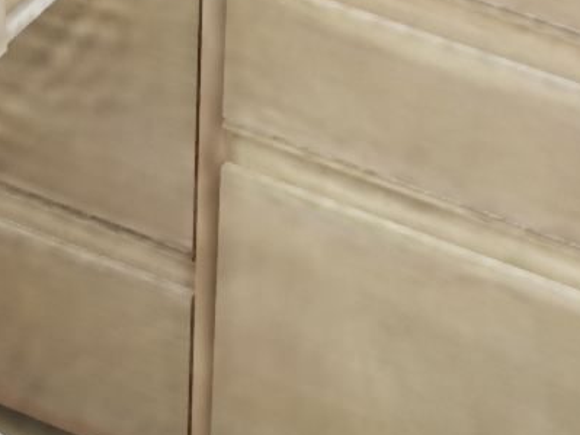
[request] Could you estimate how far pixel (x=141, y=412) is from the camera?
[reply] 168 cm
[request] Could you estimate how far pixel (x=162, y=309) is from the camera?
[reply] 161 cm
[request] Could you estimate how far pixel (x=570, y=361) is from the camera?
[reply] 144 cm
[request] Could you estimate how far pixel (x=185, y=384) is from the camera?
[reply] 164 cm
